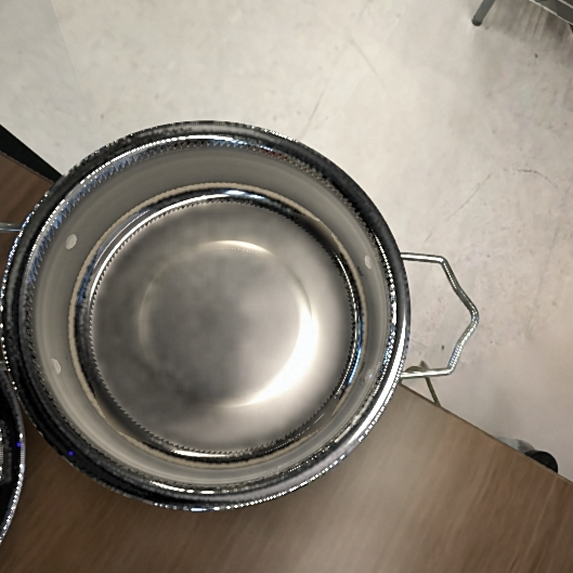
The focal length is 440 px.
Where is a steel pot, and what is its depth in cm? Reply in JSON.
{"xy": [221, 301], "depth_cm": 14.0}
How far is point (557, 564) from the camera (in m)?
0.150
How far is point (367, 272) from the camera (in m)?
0.136
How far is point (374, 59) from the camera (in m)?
0.997
